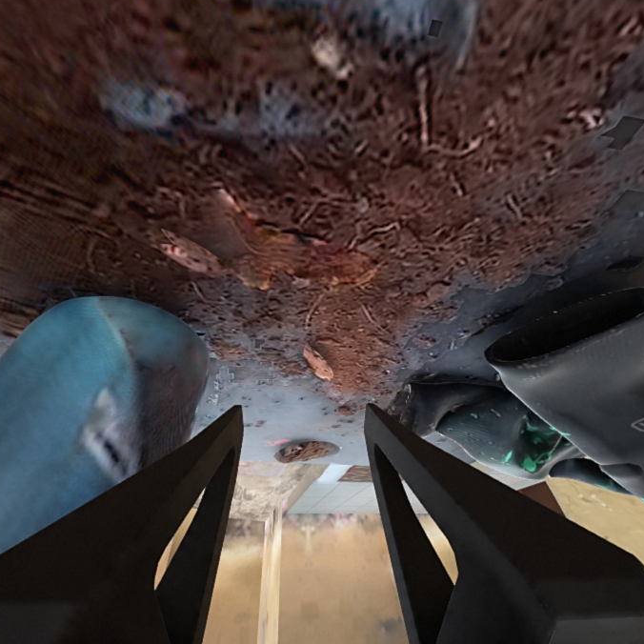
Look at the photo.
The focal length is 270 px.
Query: Am I right that the surface at column 360, row 346 is closer to the camera than the surface at column 405, row 514, or not? True or false?
Result: false
Query: Is the camera more than 10 cm away from the glove @ column 595, row 373? True or false?
Result: true
Query: What is the depth value of the dry leaf @ column 313, row 361? Report lengths in cm. Tell me briefly.
Result: Maybe 17.4 cm.
Query: If you measured from the camera, would the surface at column 62, row 473 or the surface at column 417, row 378 be closer? Tell me briefly.
Result: I'd say the surface at column 62, row 473.
Query: What's farther from the viewpoint: the surface at column 217, row 258 or the surface at column 426, row 367? Tell me briefly.
Result: It would be the surface at column 426, row 367.
